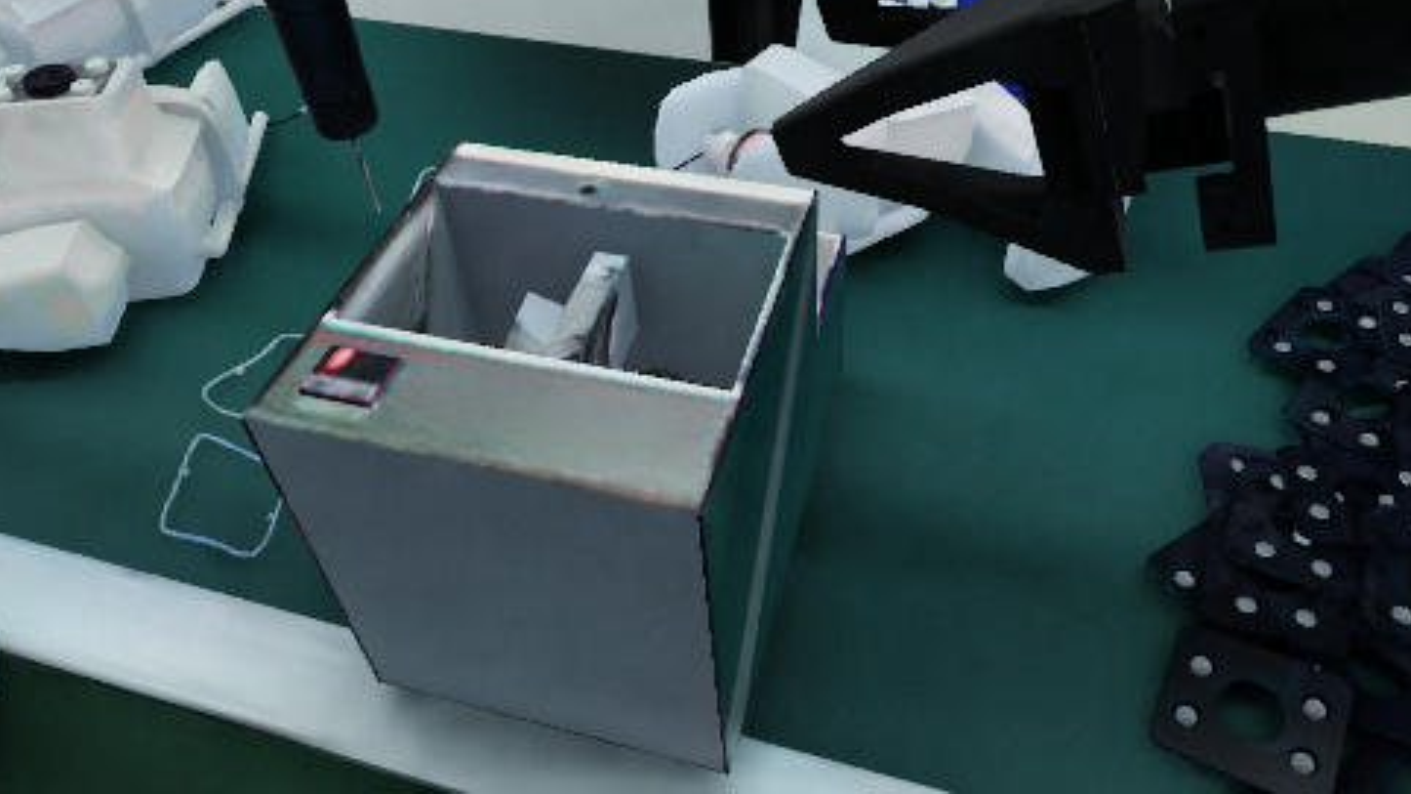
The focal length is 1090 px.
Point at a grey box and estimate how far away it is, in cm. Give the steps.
Pixel: (487, 317)
Edge pixels: (458, 702), (602, 161)
Size in the image = √((602 - 458)² + (702 - 161)²) = 560 px
Physical size ≈ 18.7 cm
Distance from the camera = focal length × physical size / size in the image = 1090 × 18.7 / 560 = 36.4 cm
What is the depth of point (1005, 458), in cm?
44.9
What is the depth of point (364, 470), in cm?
28.8
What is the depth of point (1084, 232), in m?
0.226
